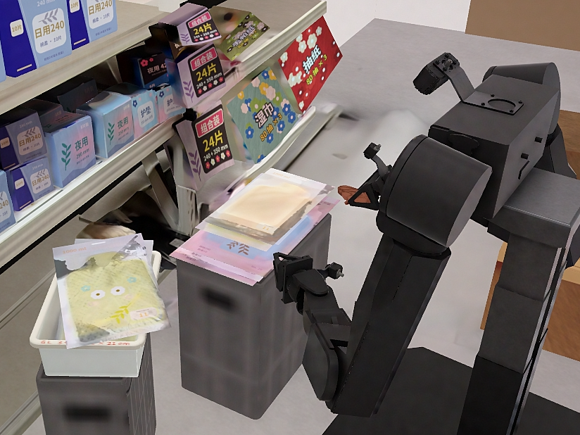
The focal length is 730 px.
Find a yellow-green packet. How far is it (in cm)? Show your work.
Pixel: (96, 272)
Edge pixels: (59, 298), (156, 278)
Size in the image = sqrt((156 - 59)^2 + (298 - 278)^2) = 99 px
True size: about 19.1 cm
Depth = focal length * true size / size in the image = 730 * 19.1 / 99 = 140.8 cm
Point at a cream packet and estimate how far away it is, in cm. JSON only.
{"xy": [269, 217], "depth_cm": 173.5}
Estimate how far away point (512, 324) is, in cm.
115.9
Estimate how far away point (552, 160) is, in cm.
129.8
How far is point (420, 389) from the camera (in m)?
1.643
